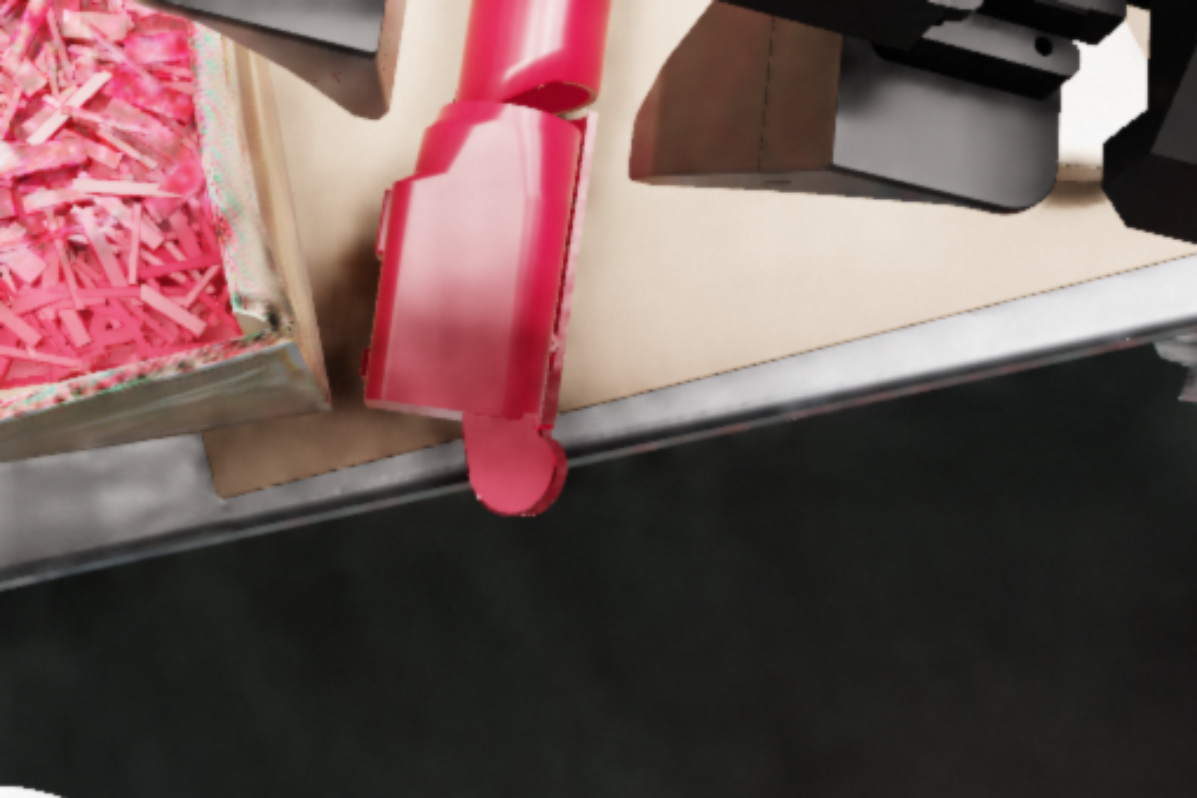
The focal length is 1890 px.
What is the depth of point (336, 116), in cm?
35.7
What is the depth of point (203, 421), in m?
0.34
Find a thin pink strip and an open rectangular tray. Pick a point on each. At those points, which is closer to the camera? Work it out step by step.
Thin pink strip: pixel (111, 186), depth ≈ 33.9 cm
Open rectangular tray: pixel (130, 407), depth ≈ 30.2 cm
Depths: 30.2 < 33.9
Closer: open rectangular tray
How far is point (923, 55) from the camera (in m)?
0.22
